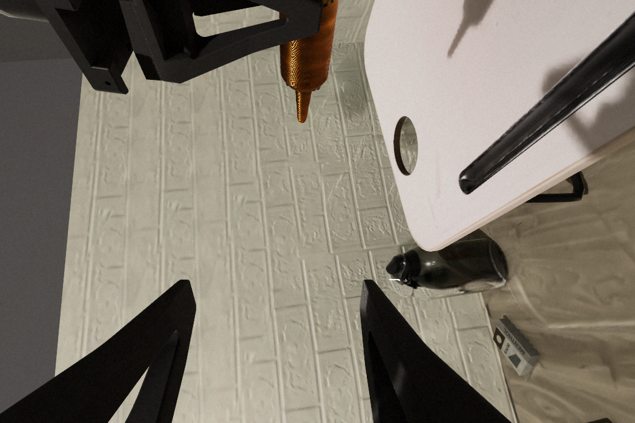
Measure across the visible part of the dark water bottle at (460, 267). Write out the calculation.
True size ~ 22.7 cm
Edge pixels: (393, 278), (504, 260)
Size in pixels = sqrt((504 - 393)**2 + (278 - 260)**2) = 112 px
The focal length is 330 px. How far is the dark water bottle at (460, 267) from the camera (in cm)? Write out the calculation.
Distance = focal length * true size / size in pixels = 330 * 22.7 / 112 = 66.9 cm
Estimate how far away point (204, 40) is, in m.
0.163
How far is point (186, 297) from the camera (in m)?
0.102
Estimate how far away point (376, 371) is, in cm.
9.2
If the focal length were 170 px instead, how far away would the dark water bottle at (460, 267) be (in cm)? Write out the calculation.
Distance = focal length * true size / size in pixels = 170 * 22.7 / 112 = 34.5 cm
